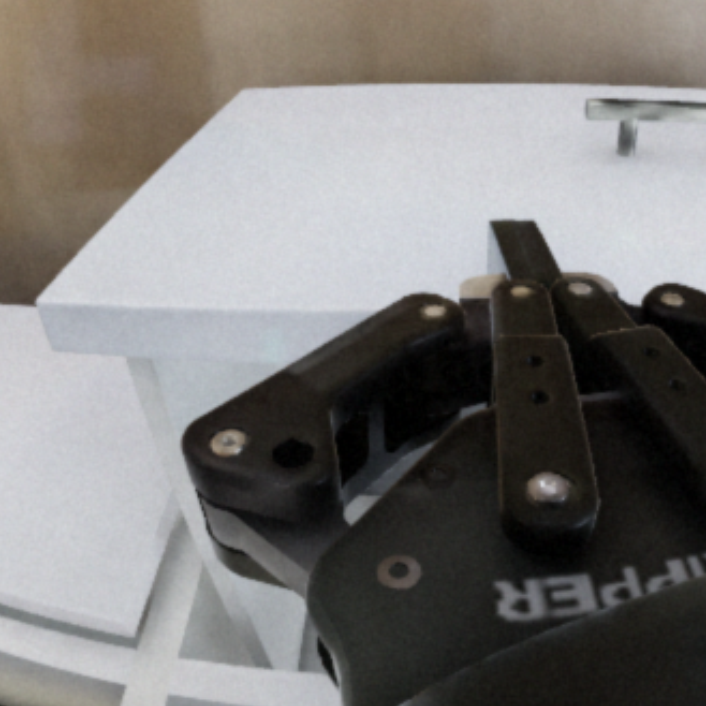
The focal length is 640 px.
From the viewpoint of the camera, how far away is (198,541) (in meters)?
0.288

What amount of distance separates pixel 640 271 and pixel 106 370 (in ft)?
1.220

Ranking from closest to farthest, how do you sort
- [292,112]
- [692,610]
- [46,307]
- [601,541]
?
[692,610] → [601,541] → [46,307] → [292,112]

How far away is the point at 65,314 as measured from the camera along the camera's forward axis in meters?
0.181

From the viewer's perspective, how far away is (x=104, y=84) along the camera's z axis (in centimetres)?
48.2

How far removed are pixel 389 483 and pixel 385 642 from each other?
504mm

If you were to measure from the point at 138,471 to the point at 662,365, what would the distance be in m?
0.326

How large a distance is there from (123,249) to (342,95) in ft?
0.653

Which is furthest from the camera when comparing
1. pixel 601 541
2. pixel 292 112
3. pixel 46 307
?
pixel 292 112

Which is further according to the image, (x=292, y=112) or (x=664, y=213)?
(x=292, y=112)

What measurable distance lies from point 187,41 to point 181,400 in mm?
340

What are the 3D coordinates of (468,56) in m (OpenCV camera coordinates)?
(0.087, -0.224, 0.440)

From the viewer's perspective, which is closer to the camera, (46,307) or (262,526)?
(262,526)

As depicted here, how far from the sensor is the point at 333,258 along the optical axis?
0.627ft

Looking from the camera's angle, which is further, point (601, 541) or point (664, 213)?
point (664, 213)

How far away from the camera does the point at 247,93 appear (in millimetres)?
368

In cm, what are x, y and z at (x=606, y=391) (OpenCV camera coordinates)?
(4.2, 0.8, 10.1)

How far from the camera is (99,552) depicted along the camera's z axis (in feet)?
1.017

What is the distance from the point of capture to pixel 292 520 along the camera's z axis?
87 millimetres

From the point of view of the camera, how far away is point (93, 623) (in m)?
0.285

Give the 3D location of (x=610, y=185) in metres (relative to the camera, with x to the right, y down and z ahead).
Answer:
(0.099, -0.062, 0.223)

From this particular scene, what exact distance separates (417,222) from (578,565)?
154 millimetres

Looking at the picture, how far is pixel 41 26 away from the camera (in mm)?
453
